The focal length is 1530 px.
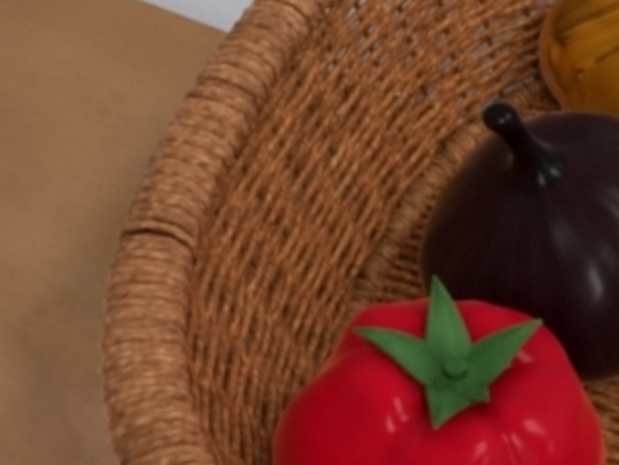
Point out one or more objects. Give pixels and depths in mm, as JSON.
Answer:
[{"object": "red tomato", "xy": [468, 446], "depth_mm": 349}]

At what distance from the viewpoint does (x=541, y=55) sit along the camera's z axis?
1.705 ft

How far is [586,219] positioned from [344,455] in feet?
0.315

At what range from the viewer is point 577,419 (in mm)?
362

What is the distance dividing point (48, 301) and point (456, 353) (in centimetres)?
16.8

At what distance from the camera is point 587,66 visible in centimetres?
49.2

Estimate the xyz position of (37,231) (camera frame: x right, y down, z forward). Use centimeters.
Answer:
(-9.0, 0.0, 50.9)

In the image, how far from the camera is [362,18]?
48.9 cm

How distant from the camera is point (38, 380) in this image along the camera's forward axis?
18.25 inches

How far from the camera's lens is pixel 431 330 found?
1.211 ft

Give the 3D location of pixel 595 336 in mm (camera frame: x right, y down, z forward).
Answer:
(75, 27, 400)

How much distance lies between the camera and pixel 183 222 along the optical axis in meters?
0.383

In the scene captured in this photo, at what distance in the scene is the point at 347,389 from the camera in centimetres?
36.2
